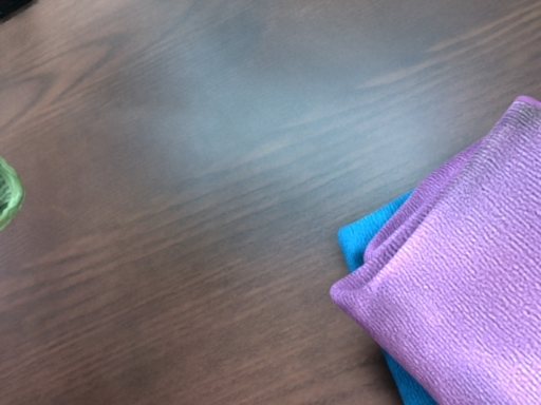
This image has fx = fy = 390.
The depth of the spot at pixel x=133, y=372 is 288 mm.
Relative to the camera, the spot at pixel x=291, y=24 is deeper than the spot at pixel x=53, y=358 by 70 mm.
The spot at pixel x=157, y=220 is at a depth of 335 mm.
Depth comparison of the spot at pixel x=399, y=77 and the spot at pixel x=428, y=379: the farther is the spot at pixel x=399, y=77.
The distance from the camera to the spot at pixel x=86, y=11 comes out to 489 mm.
